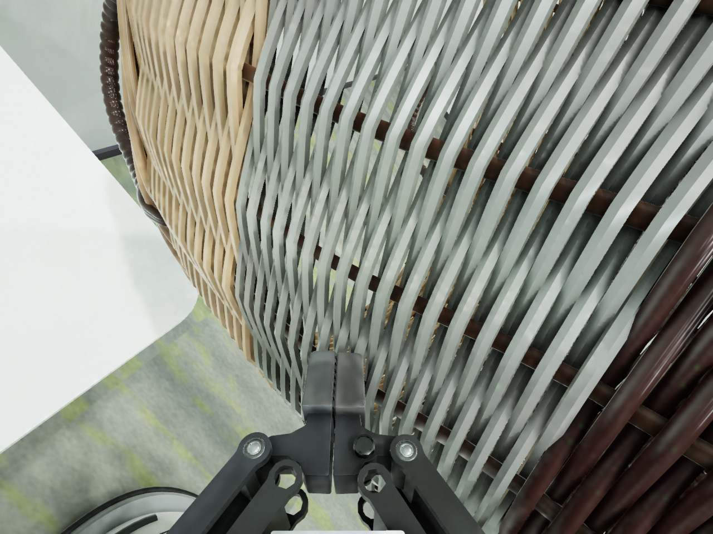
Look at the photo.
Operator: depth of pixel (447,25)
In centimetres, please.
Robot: Depth: 8 cm.
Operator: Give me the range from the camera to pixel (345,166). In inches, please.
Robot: Roughly 4 in.
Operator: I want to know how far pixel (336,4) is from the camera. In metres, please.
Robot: Roughly 0.09 m from the viewpoint.
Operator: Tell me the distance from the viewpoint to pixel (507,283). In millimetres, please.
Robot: It's roughly 81 mm from the lens.
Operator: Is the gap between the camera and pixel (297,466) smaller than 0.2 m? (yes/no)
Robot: yes
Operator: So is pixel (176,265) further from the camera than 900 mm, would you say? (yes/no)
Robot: no
